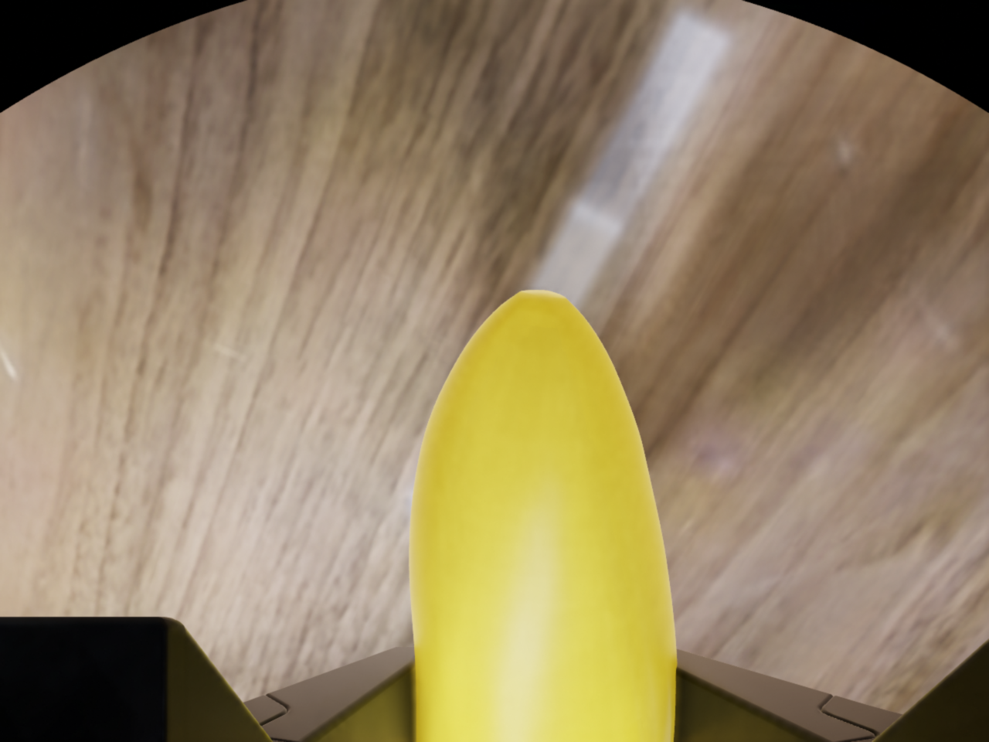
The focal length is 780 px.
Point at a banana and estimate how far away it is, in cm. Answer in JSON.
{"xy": [552, 433], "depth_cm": 7.4}
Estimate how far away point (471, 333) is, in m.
0.144
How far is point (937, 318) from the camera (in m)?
0.135
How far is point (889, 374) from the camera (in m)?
0.139
